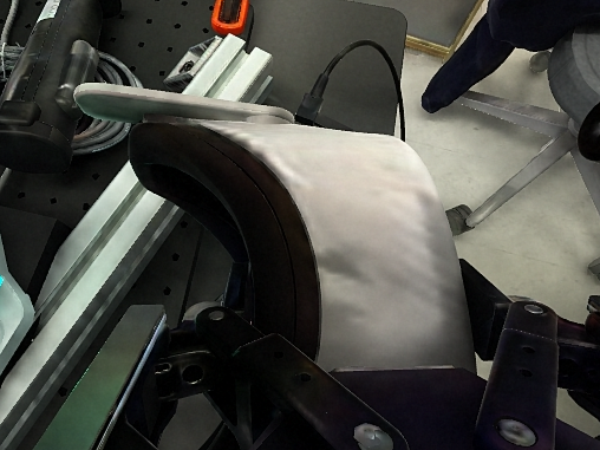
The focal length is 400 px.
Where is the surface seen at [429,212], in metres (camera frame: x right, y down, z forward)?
(0.047, -0.005, 0.151)

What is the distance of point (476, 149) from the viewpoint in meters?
1.16

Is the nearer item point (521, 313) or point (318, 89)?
point (521, 313)

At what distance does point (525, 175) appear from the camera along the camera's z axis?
981 millimetres

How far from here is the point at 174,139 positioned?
6.22 inches

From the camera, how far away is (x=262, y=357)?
89 millimetres

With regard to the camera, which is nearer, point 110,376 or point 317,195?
point 110,376

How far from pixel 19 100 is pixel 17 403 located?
0.18 meters

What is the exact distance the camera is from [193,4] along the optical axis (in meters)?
0.36

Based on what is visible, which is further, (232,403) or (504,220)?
(504,220)

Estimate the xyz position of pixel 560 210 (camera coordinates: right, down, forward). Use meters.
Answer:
(0.689, -0.037, 1.115)

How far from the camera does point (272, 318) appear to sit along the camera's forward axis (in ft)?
0.43

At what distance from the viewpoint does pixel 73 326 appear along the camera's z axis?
0.23m

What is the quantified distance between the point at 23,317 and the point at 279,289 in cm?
16.7

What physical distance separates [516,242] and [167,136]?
1.10m

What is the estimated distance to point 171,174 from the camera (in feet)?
0.69

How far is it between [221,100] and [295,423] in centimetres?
13.0
